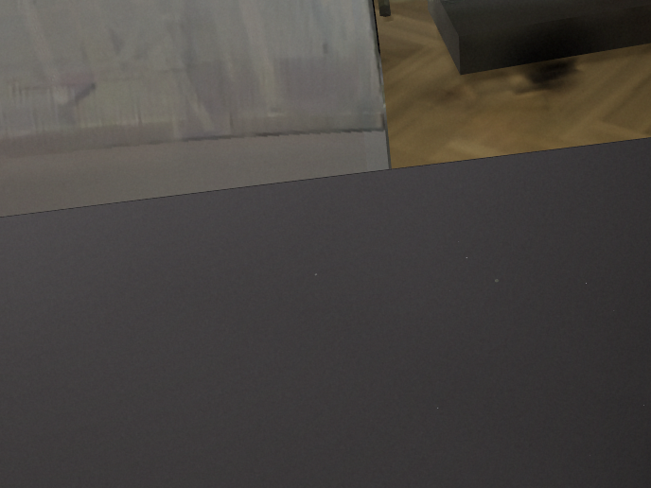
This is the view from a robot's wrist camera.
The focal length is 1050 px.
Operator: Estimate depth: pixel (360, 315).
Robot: 570 millimeters
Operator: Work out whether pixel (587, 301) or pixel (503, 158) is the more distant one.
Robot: pixel (503, 158)
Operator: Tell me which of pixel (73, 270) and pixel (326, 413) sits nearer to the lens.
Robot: pixel (326, 413)
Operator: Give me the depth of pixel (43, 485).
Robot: 497 millimeters
